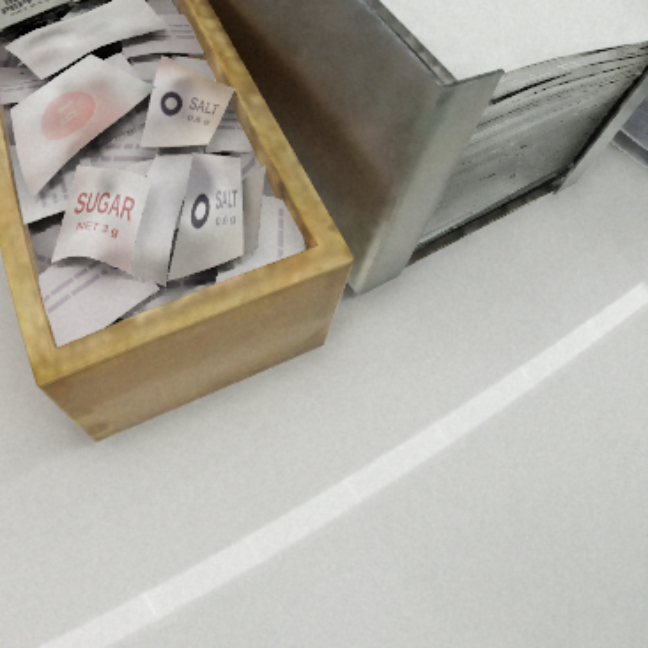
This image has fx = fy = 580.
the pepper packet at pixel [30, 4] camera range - 17.6cm.
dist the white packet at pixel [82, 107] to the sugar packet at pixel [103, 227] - 4.8cm.
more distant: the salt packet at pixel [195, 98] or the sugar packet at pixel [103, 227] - The salt packet.
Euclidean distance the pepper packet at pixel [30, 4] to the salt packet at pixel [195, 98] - 8.9cm.
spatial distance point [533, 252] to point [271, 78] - 13.5cm.
